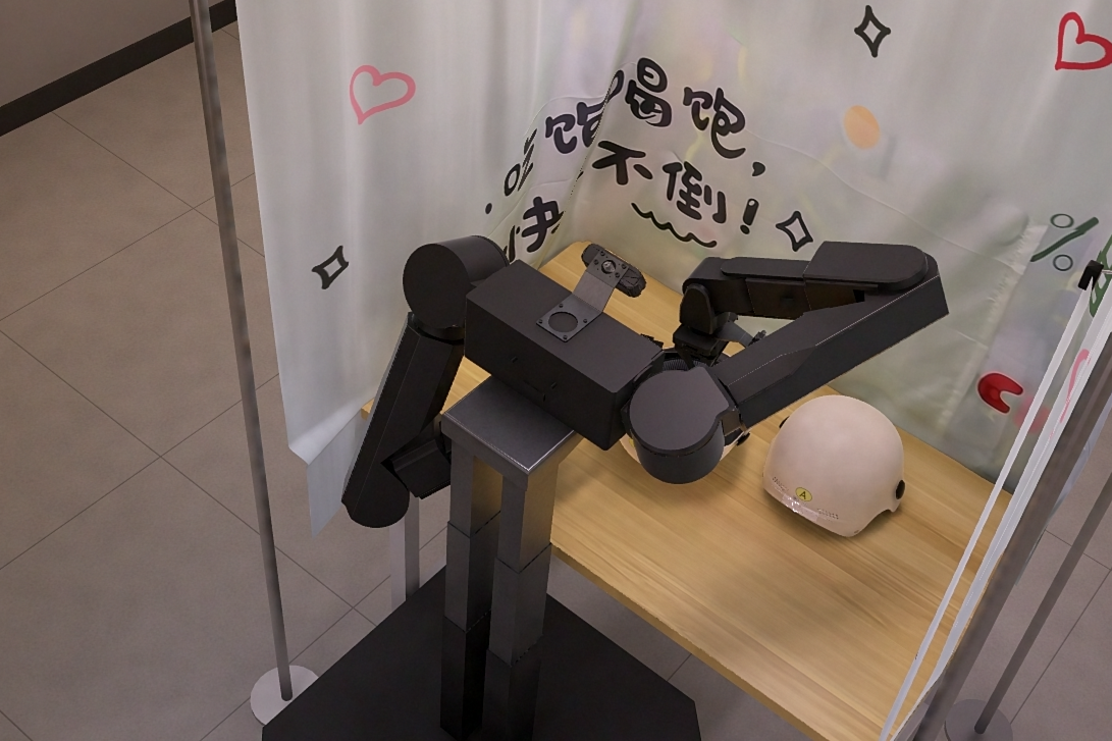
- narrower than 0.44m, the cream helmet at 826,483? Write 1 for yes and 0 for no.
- 1
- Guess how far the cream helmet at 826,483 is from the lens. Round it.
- 2.2m
